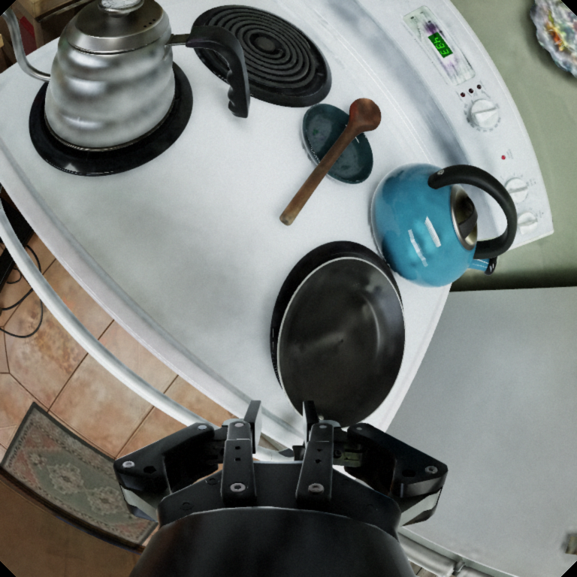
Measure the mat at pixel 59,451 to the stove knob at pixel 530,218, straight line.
171.0 centimeters
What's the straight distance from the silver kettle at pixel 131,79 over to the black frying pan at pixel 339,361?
36.5 centimeters
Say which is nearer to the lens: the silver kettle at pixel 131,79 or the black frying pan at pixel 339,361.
The silver kettle
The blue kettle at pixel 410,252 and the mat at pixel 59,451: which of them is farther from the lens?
The mat
